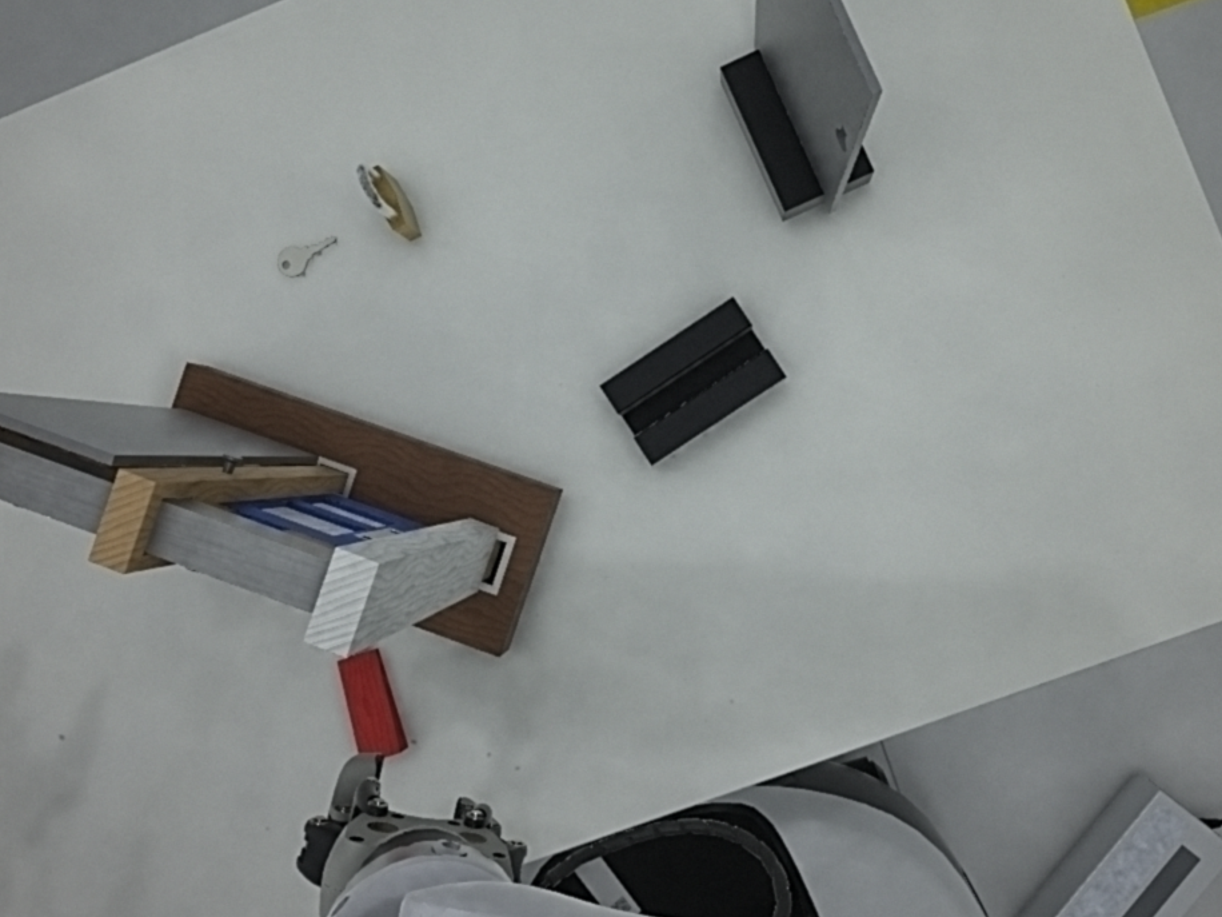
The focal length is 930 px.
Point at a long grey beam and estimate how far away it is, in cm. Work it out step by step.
Position in the image: (183, 519)
Edge pixels: (227, 583), (250, 519)
Apparent size = √((250 − 227)² + (583 − 519)²) = 68 px
Actual size ≈ 3.1 cm
Distance = focal length × actual size / apparent size = 930 × 3.1 / 68 = 42.4 cm
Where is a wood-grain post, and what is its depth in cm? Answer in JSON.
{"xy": [375, 594], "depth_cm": 39.5}
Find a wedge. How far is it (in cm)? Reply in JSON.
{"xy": [375, 724], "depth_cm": 59.8}
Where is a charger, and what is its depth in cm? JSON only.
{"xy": [1115, 880], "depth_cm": 109.4}
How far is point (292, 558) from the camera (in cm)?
40.0
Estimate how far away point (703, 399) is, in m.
0.57
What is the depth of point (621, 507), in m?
0.60
